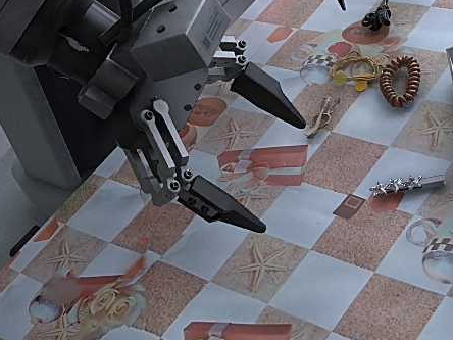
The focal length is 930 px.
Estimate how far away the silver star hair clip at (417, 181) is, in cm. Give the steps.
True size ≈ 6.6 cm
Endpoints: (370, 189), (444, 177)
Size in the image = √((444 − 370)² + (189 − 177)²) = 75 px
Distance from the camera = focal length × true size ÷ size in the image = 930 × 6.6 ÷ 75 = 81.8 cm
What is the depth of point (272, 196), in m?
0.86
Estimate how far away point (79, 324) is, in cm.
82.2
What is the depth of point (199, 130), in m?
0.96
